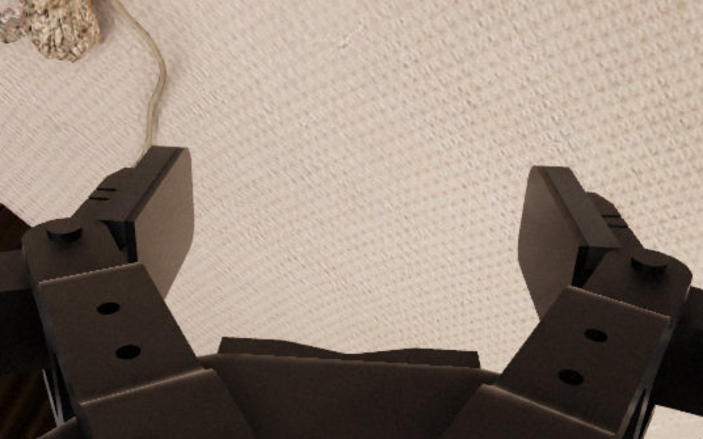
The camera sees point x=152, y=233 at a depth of 12.6 cm.
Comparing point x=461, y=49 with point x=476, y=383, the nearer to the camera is point x=476, y=383.
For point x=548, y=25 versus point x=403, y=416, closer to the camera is point x=403, y=416.
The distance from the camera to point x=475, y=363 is 8.8 cm.
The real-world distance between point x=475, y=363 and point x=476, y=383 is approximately 0.5 cm.
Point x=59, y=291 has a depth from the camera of 8.5 cm.
